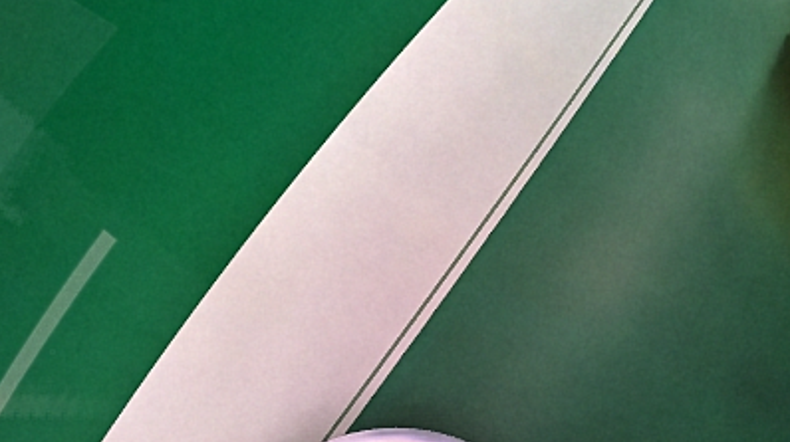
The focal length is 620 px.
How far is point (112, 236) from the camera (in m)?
0.128
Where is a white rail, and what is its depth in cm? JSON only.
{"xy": [554, 14], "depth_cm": 13.2}
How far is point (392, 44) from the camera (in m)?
0.135
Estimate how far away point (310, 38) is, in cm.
13.5
